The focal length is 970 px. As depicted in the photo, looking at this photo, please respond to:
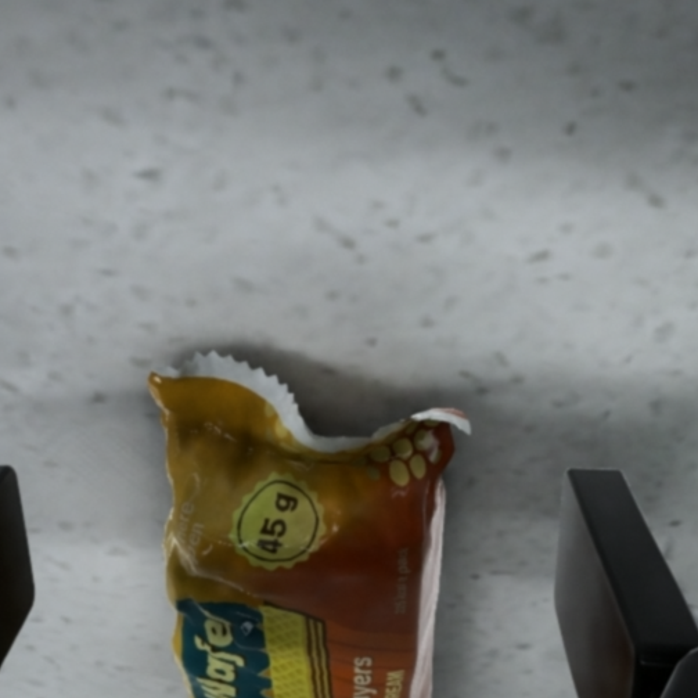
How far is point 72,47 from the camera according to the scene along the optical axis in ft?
0.388

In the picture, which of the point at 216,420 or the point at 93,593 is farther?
the point at 93,593

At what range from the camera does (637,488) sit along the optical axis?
0.526 ft

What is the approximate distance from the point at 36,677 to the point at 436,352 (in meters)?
0.113

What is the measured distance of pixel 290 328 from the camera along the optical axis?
0.467 feet

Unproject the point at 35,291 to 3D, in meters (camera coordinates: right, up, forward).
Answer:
(-0.045, 0.008, 0.139)

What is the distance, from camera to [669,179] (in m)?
0.127

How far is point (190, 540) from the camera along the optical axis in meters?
0.136

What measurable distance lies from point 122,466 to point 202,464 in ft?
0.086

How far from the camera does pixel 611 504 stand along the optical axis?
111 mm

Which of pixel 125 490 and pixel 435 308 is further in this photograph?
pixel 125 490

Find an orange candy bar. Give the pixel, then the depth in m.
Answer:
[266, 639], 0.145 m

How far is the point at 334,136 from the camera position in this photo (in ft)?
0.407

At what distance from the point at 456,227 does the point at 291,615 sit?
6.1cm

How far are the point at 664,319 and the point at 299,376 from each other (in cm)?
5.5

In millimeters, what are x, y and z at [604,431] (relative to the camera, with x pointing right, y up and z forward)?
(41, -13, 153)

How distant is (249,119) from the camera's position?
0.404 ft

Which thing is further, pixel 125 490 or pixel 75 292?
pixel 125 490
